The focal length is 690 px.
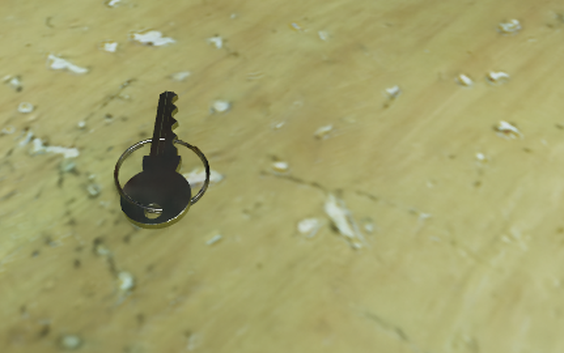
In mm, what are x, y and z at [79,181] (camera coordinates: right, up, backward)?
(-46, -1, -152)

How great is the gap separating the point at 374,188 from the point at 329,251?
2.0cm

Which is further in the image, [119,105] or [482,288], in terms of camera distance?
[119,105]

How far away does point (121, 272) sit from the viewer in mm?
138

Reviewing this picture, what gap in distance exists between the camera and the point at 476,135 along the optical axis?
16.8 centimetres

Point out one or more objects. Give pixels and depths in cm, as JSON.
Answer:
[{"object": "dark grey key", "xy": [172, 199], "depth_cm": 14.8}]

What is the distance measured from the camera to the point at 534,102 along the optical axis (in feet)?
0.58

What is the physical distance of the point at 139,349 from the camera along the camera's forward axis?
128 mm

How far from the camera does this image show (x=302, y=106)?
171mm

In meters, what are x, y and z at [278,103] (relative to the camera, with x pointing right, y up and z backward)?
(-0.001, 0.018, -0.171)

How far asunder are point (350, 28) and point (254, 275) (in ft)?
0.27

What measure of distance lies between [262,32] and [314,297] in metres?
0.08

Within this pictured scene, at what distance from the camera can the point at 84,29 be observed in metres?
0.18

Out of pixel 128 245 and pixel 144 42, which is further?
pixel 144 42

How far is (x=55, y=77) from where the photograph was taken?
17.2 centimetres

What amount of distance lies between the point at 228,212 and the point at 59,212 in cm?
3.7

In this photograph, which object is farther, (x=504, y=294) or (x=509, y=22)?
(x=509, y=22)

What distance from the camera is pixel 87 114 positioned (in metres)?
0.17
